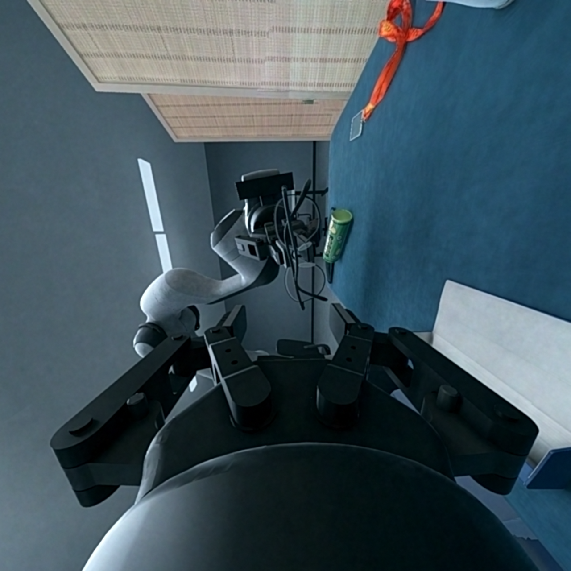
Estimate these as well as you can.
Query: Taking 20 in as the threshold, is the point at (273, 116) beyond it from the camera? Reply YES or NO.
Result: YES
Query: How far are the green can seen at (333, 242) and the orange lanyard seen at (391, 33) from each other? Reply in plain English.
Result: Just about 17.9 in.
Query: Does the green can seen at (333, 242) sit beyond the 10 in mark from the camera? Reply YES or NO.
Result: YES
